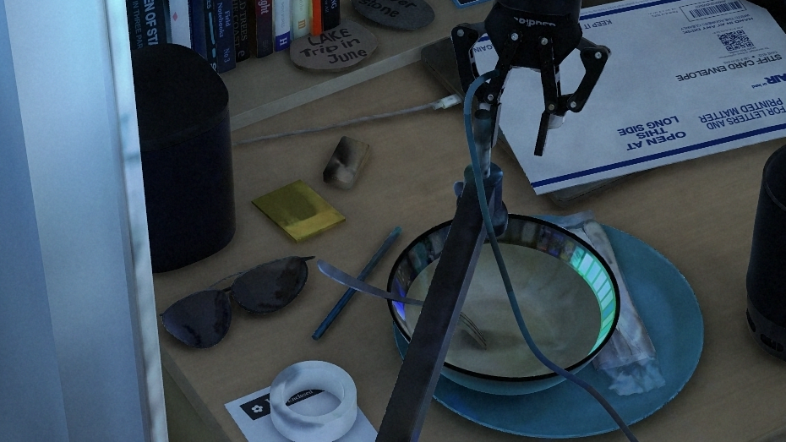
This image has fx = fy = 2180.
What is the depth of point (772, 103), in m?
2.091
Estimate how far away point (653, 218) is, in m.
2.009
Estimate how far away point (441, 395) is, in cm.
182.9
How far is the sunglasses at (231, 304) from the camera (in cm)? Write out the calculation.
Real size: about 13.8 cm
Opposite edges: (172, 334), (307, 267)
Size in the image = sqrt((307 - 172)^2 + (334 - 267)^2) = 151 px
Depth = focal length * real size / size in the image = 2180 * 13.8 / 151 = 199.2 cm
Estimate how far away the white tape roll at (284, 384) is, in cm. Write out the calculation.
Real size: about 7.2 cm
Opposite edges: (269, 401), (356, 401)
Size in the image = 356 - 269 = 87 px
Depth = focal length * real size / size in the image = 2180 * 7.2 / 87 = 180.4 cm
